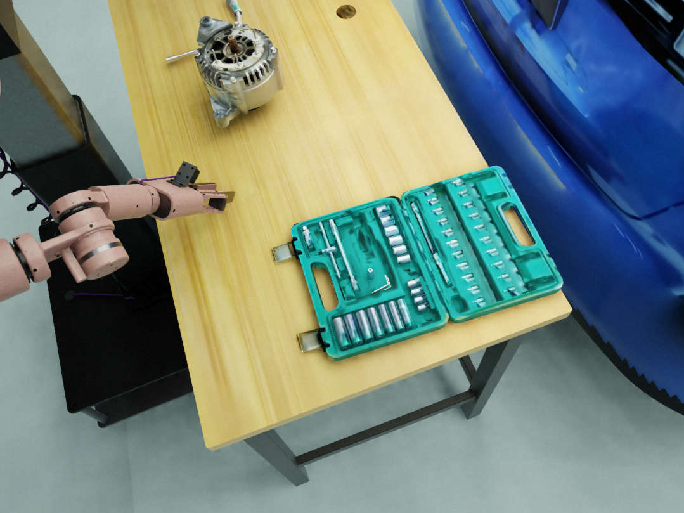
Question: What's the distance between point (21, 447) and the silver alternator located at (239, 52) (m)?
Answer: Looks like 1.33m.

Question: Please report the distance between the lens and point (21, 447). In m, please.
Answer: Somewhere near 1.70m.

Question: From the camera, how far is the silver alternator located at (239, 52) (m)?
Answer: The silver alternator located at (239, 52) sits about 1.07m away.

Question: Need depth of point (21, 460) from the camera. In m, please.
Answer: I'd estimate 1.68m.

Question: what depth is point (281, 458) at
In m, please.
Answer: Around 1.25m.

